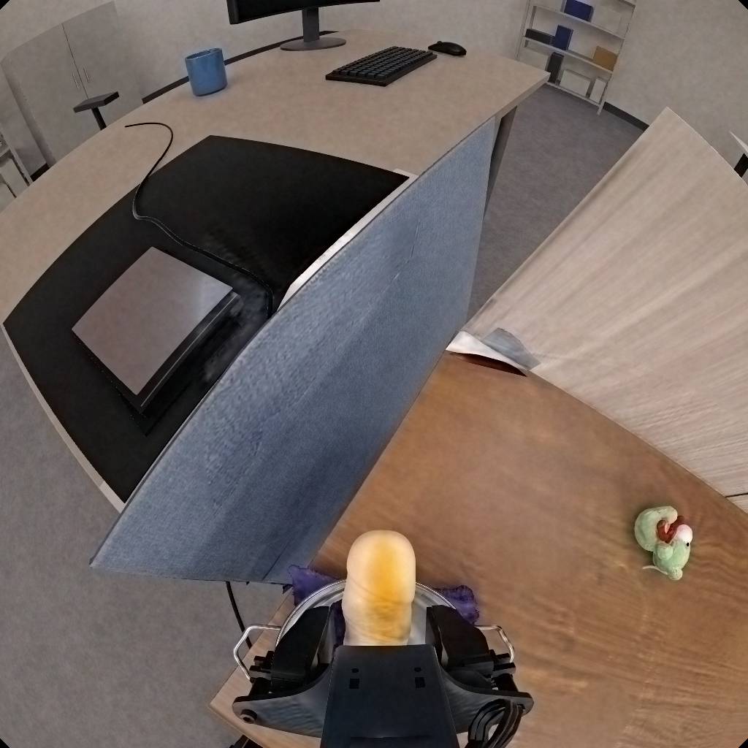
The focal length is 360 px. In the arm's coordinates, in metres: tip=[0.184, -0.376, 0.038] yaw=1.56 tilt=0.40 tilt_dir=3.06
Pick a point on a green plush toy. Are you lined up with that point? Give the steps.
Green plush toy: at (668, 555)
Spot straight below the gripper: (378, 620)
Error right in the image ≈ 0.204 m
Error up in the image ≈ 0.006 m
Image right, in the arm's axes = (cos(yaw), sin(yaw)) = (cos(1.56), sin(1.56)) = (0.011, 1.000)
Image up, in the arm's axes = (-sin(yaw), cos(yaw)) = (-1.000, 0.011)
Move = error right * image right + error up * image up = 0.204 * (0.011, 1.000) + 0.006 * (-1.000, 0.011) = (-0.004, 0.204) m
Goal = tip + move = (0.184, -0.376) + (-0.004, 0.204) = (0.180, -0.172) m
Distance to move = sqrt((-0.004)^2 + 0.204^2) = 0.204 m
Lined up (within 0.02 m)? 0.204 >= 0.02, so no
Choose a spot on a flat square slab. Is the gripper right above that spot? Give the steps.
Flat square slab: at (172, 302)
Spot straight below the gripper: (378, 620)
Error right in the image ≈ -0.163 m
Error up in the image ≈ 0.208 m
Image right, in the arm's axes = (cos(yaw), sin(yaw)) = (cos(1.56), sin(1.56)) = (0.011, 1.000)
Image up, in the arm's axes = (-sin(yaw), cos(yaw)) = (-1.000, 0.011)
Move = error right * image right + error up * image up = -0.163 * (0.011, 1.000) + 0.208 * (-1.000, 0.011) = (-0.210, -0.161) m
Goal = tip + move = (0.184, -0.376) + (-0.210, -0.161) = (-0.026, -0.537) m
Distance to move = sqrt((-0.210)^2 + (-0.161)^2) = 0.265 m
Lined up (within 0.02 m)? 0.265 >= 0.02, so no
